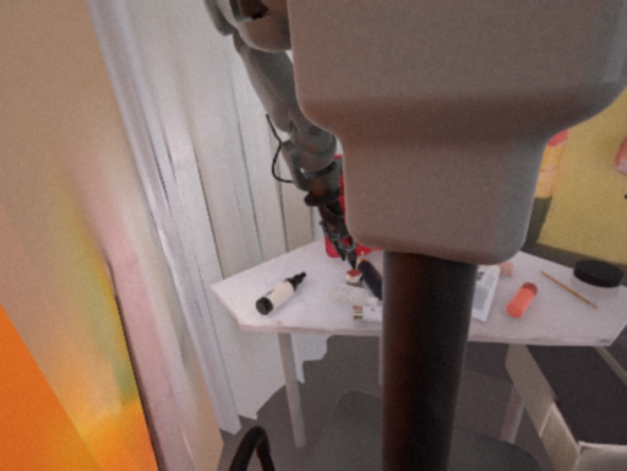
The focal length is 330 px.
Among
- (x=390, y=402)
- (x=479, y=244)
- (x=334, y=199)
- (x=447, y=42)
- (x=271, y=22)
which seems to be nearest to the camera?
(x=447, y=42)

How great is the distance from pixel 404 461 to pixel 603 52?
2.110ft

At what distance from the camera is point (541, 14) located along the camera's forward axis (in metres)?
0.25

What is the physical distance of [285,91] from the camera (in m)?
0.61

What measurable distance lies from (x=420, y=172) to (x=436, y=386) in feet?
1.09

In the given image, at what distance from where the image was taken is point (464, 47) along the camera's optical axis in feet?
0.90

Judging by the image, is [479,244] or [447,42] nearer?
[447,42]

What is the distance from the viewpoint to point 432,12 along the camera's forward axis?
0.905 feet

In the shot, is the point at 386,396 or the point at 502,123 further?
the point at 386,396

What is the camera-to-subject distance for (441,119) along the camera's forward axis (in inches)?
12.40

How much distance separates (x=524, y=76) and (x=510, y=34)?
0.03 meters

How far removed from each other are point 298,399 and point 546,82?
109.9 cm

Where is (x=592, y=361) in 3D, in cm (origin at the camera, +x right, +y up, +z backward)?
(64.8, -29.2, -77.9)

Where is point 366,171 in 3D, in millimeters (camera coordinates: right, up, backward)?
(62, 74, -387)

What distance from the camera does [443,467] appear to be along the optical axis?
60.8 cm

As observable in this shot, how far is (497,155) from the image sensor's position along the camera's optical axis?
1.046 feet

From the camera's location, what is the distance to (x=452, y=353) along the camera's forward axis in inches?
18.81
